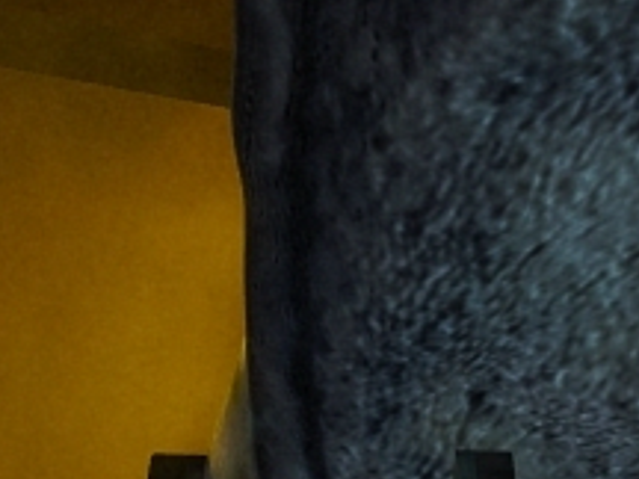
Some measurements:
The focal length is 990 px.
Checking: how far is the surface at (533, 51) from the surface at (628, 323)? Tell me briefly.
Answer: 54 millimetres
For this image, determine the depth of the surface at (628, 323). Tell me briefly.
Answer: That's 144 millimetres.
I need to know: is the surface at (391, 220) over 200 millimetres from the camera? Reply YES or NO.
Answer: NO
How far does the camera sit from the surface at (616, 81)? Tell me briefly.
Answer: Roughly 117 millimetres from the viewpoint.
